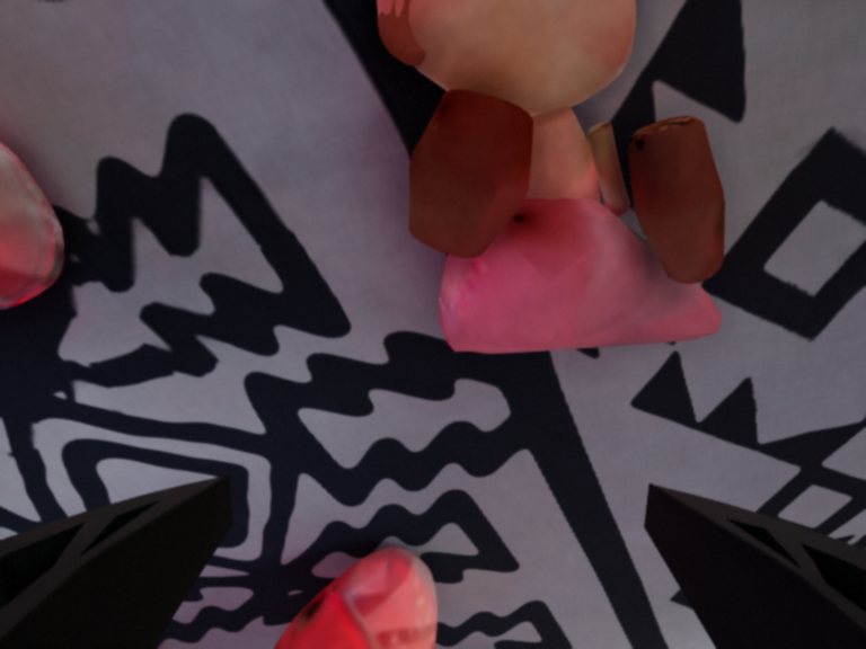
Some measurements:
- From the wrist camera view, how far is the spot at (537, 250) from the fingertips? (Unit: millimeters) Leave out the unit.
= 62
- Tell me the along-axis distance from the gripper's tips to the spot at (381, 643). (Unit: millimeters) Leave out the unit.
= 85
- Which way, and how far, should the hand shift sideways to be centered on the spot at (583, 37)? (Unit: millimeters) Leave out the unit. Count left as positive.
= -27
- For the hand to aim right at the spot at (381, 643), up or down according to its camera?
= down
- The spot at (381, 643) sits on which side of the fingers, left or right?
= left
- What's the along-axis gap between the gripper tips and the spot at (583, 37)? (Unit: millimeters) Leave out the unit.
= 7
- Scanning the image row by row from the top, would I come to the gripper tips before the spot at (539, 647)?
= yes
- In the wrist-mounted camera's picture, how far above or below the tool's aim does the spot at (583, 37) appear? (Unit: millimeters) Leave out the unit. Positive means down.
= -98
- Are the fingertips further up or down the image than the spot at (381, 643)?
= up
